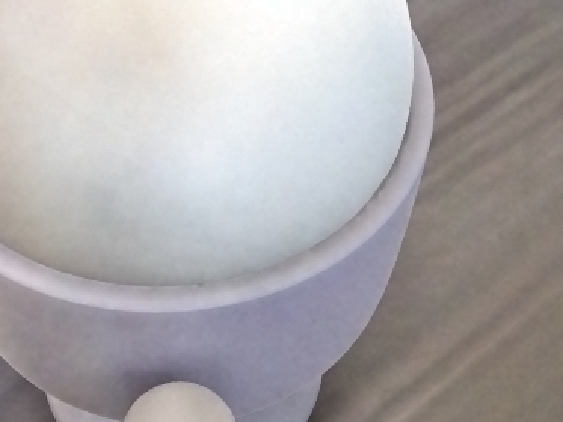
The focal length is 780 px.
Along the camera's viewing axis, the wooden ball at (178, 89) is 4.9 cm out.
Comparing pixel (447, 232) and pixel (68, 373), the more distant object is pixel (447, 232).
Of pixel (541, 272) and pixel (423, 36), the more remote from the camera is pixel (423, 36).
